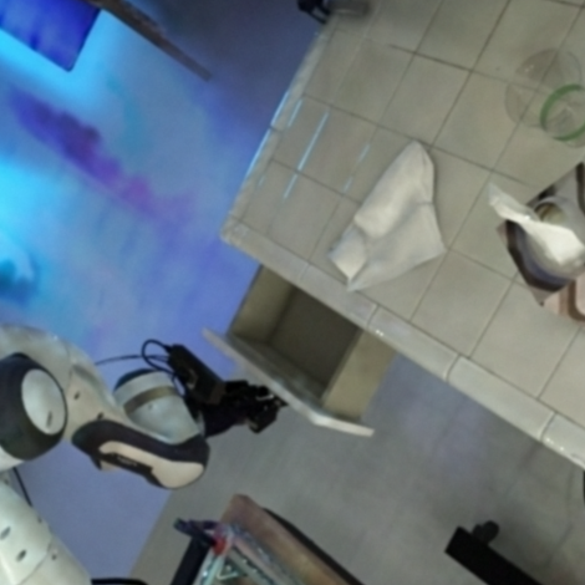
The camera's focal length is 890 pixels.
the white napkin at 413,235 depth from viewpoint: 1.24 m
depth of the surface at 437,269: 1.21 m
spatial distance the white napkin at 413,235 to the clear plastic cup at 571,106: 0.29 m
the clear plastic cup at 571,106 depth: 1.02 m
the surface at 299,568/the surface at 320,473 farther from lens: the surface at 320,473
3D dist the surface at 299,568 to the surface at 320,473: 1.08 m
nearer to lens (the surface at 437,379 / the surface at 203,446): the surface at 203,446
depth reading for the surface at 538,451: 2.01 m
